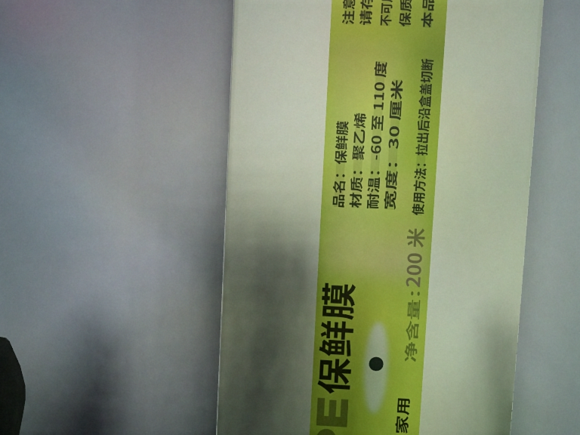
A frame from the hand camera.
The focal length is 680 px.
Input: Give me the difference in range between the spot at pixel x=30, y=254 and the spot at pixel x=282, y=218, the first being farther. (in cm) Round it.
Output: About 4 centimeters
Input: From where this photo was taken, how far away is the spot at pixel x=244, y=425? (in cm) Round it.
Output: About 17 centimeters
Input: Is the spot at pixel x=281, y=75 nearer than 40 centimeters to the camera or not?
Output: Yes
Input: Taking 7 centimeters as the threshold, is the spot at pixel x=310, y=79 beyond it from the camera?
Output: Yes
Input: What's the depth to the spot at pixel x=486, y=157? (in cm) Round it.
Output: About 16 centimeters
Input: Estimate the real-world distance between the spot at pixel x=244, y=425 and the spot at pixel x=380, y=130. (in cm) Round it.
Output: About 8 centimeters
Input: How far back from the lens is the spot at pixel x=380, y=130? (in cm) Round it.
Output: About 16 centimeters
